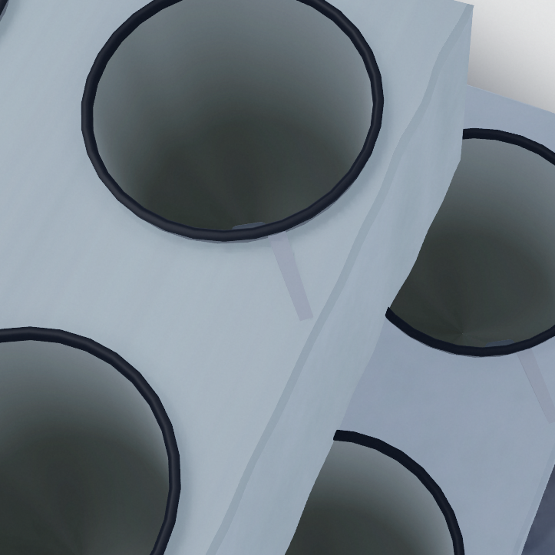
Q1. does the spot at (170, 493) sit closer to the lens than the spot at (357, 150) does
[A] No
[B] Yes
A1. [B] Yes

Q2. Checking: how far is the spot at (422, 445) from my camera right now?
[A] 27 cm
[B] 109 cm
[C] 13 cm
[D] 54 cm
A2. [A] 27 cm

Q3. Find the distance between the spot at (487, 12) and the camera.
[A] 13 cm
[B] 59 cm
[C] 128 cm
[D] 27 cm
A3. [B] 59 cm

Q4. Is the spot at (447, 150) in front of the spot at (18, 224), as seen from the camera?
[A] No
[B] Yes
A4. [A] No

